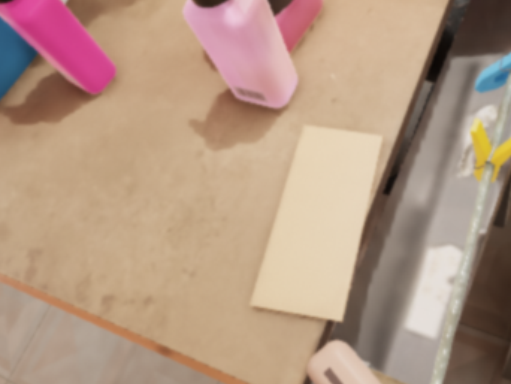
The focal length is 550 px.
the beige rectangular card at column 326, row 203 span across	2.7 inches.
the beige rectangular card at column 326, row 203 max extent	5.8 inches.
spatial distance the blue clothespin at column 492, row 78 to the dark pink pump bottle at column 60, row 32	13.7 inches.
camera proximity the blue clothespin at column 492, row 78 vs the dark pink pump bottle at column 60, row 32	The blue clothespin.
